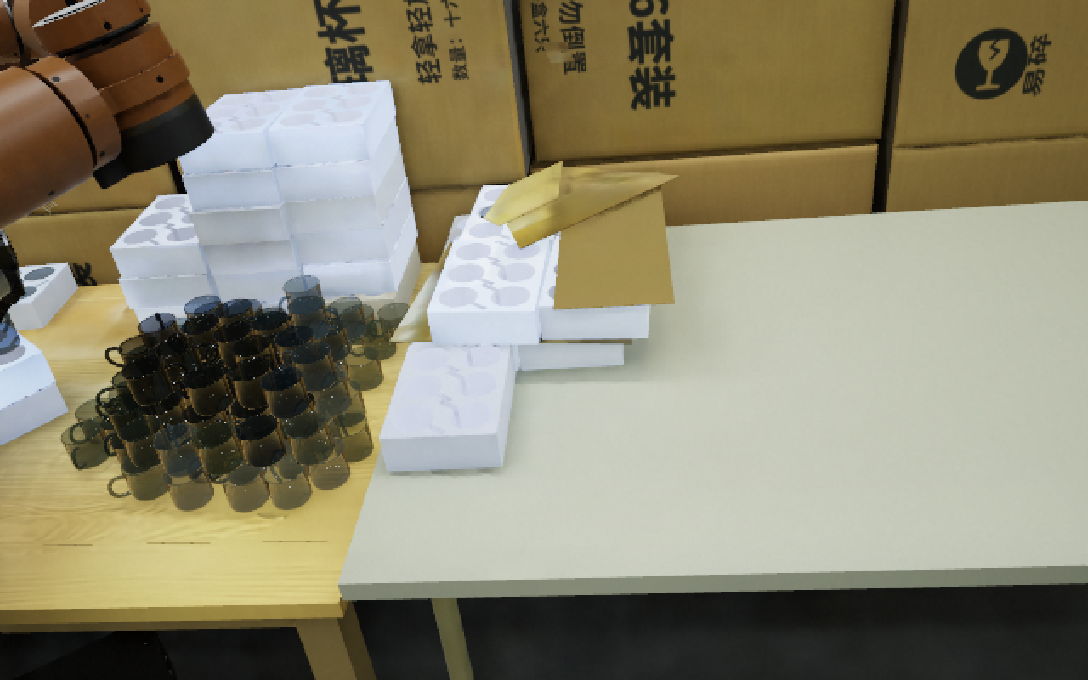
[INFO] the brown cardboard sheet at <589, 191> distance from lens (cm): 156
[INFO] the white foam block at <427, 410> physical width (cm): 16
[INFO] direct distance the white foam block at <427, 410>–the brown cardboard sheet at <589, 191> (cm): 55
[INFO] distance camera to the white foam block at <427, 410> (cm): 121
